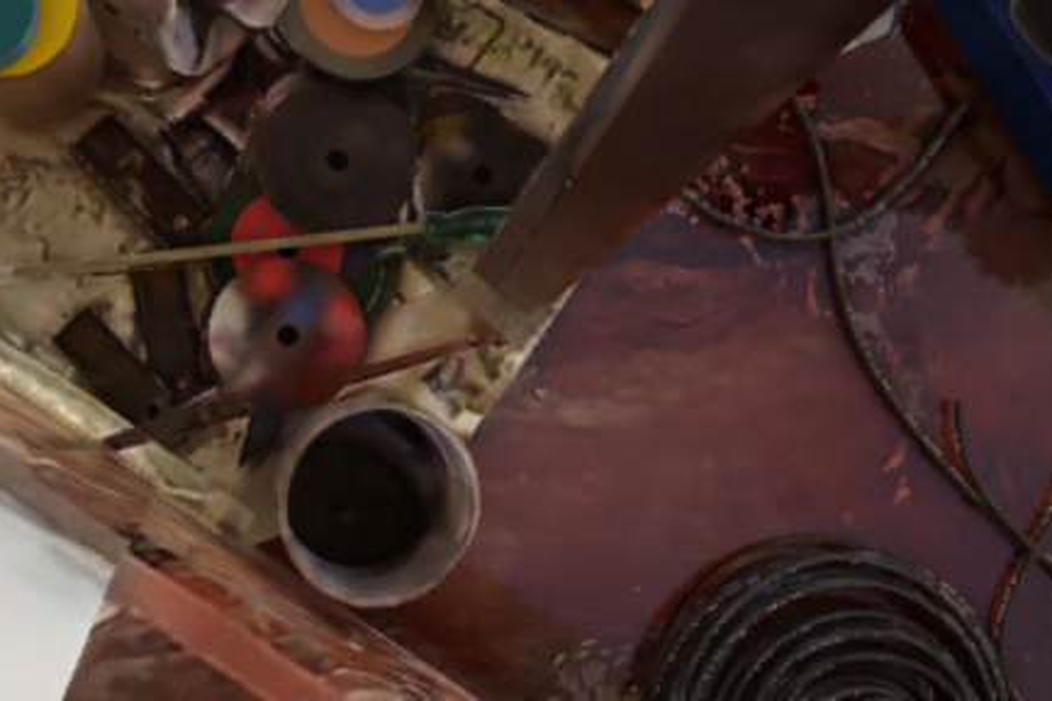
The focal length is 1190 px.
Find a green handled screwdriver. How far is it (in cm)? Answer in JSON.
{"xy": [476, 232], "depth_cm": 77.1}
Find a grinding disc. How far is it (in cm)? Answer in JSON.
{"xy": [327, 137], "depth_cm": 77.2}
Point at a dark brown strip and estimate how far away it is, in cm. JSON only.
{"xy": [181, 215], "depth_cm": 75.5}
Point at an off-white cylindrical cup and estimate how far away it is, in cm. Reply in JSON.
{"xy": [400, 475], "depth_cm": 78.7}
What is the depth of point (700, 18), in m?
0.297
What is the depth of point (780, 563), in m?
0.815
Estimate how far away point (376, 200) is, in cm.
77.7
